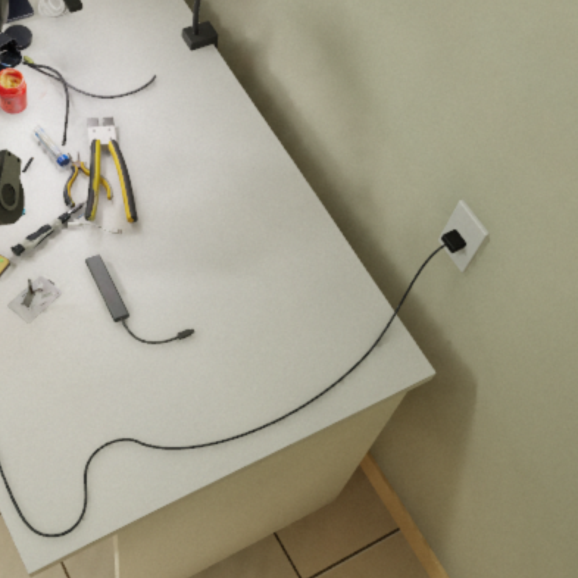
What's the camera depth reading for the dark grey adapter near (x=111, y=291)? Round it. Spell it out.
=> Five feet
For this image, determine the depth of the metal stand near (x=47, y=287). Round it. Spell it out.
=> Five feet
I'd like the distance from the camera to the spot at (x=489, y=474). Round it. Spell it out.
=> Six feet
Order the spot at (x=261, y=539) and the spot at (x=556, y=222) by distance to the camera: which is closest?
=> The spot at (x=556, y=222)
